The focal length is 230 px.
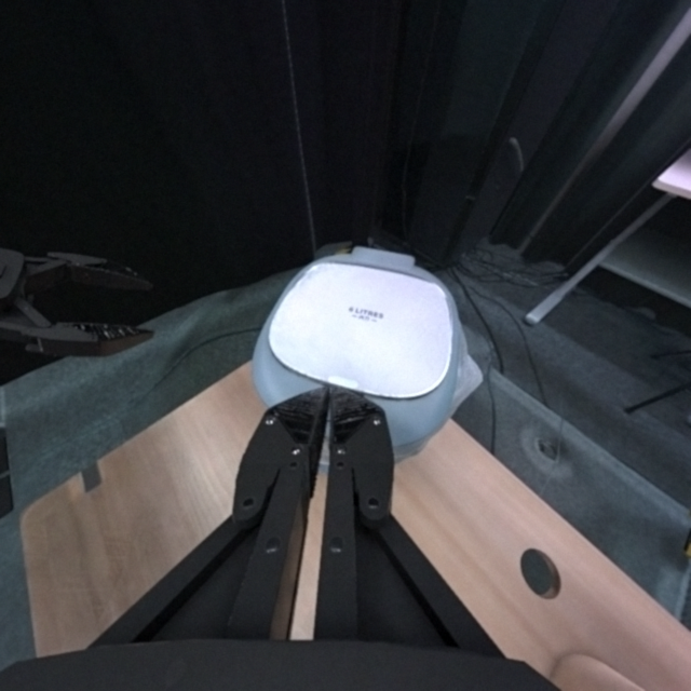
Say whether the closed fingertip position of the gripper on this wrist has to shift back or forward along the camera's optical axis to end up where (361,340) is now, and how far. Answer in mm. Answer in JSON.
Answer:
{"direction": "forward", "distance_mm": 48}

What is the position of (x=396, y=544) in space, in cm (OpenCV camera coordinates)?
(1.3, 5.2, 6.1)

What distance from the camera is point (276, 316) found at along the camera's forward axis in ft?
0.738

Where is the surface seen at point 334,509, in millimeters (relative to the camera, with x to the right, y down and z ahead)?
(-3, 46, 66)

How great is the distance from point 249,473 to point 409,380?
0.141 meters

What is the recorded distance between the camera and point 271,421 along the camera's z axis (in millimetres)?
105

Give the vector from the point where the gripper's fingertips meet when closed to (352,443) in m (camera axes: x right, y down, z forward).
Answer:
(0.013, 0.006, -0.069)

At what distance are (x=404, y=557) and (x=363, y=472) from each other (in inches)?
0.95

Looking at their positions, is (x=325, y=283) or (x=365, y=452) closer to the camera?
(x=365, y=452)

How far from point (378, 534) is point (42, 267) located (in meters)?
0.436

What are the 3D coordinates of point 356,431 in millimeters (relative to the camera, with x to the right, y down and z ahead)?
(5, 36, 99)

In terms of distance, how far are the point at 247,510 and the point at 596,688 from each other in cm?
43.5

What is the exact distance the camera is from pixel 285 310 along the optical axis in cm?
22.9

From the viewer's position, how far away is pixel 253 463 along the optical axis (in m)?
0.082

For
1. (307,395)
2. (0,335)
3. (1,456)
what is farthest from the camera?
(1,456)

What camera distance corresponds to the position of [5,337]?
22.5cm

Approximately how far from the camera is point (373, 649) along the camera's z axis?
0.032 m

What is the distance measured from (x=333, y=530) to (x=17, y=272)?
1.296 feet

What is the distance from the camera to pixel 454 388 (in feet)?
0.643

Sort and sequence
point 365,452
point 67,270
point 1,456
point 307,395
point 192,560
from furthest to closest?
point 1,456
point 67,270
point 307,395
point 365,452
point 192,560

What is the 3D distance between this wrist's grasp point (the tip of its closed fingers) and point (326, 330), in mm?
71

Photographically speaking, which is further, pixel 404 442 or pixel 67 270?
pixel 67 270

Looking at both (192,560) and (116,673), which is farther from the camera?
(192,560)

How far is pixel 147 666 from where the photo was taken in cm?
3.1

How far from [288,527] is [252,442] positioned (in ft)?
0.131

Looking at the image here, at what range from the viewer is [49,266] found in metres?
0.274

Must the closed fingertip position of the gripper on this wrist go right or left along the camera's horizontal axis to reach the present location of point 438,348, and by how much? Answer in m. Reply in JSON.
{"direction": "right", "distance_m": 0.092}
